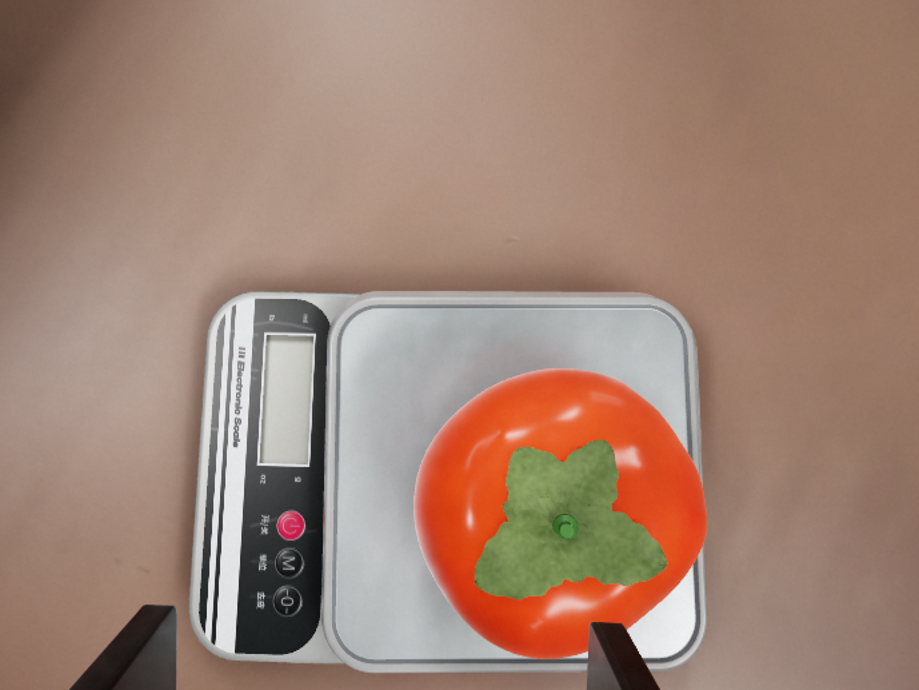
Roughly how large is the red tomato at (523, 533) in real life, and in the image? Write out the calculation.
Real span ≈ 8.4 cm
Edge pixels: (443, 594), (669, 424)
Span in the image = sqrt((669 - 443)^2 + (594 - 424)^2) = 283 px
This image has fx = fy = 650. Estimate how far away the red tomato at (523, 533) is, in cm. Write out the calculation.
Distance from the camera = focal length * real span / span in the image = 650 * 8.4 / 283 = 19.3 cm
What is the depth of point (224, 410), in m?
0.265
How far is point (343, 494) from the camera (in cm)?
24.5
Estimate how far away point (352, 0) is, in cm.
31.2
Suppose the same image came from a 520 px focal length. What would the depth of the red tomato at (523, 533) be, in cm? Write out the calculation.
Distance from the camera = focal length * real span / span in the image = 520 * 8.4 / 283 = 15.4 cm
